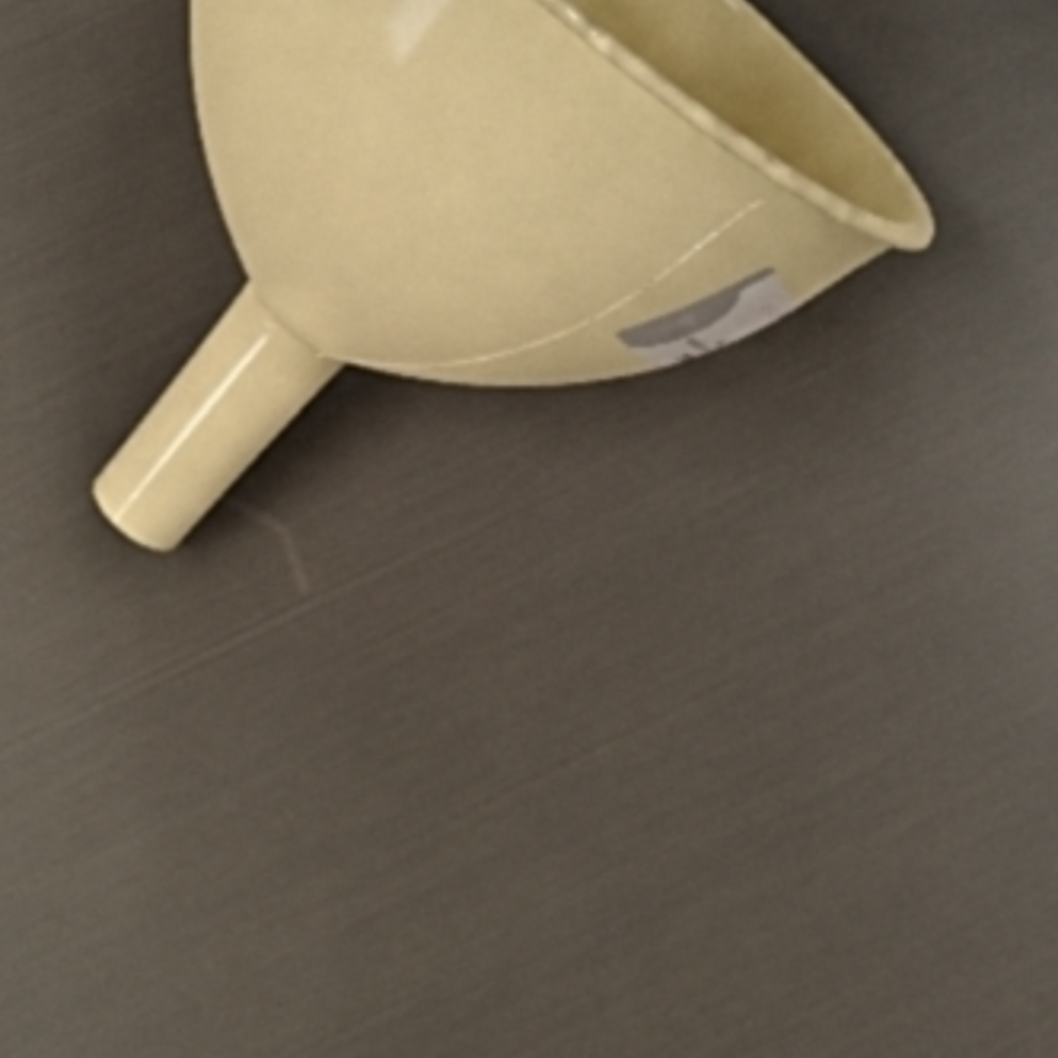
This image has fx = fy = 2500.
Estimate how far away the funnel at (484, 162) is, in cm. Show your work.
Actual size ≈ 9.8 cm
Edge pixels: (197, 109), (926, 245)
Size in the image = sqrt((926 - 197)^2 + (245 - 109)^2) = 742 px
Depth = focal length * actual size / size in the image = 2500 * 9.8 / 742 = 33.0 cm
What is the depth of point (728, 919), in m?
0.376
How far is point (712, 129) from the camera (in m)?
0.297
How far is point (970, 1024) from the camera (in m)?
0.372
